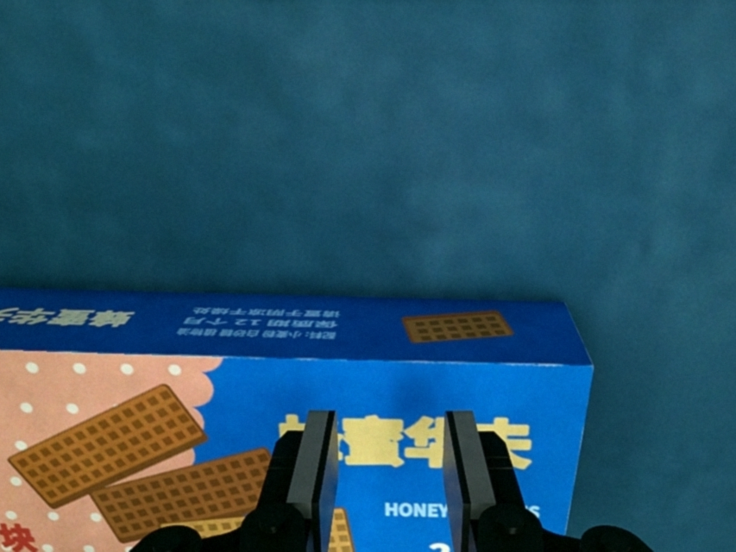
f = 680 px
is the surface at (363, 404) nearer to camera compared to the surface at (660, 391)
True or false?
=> True
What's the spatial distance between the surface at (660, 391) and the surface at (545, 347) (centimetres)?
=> 6.8
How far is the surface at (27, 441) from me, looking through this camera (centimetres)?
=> 21.1
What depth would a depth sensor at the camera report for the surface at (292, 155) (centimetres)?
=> 21.2
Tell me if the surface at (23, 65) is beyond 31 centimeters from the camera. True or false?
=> False
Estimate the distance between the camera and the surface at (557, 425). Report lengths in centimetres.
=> 19.6
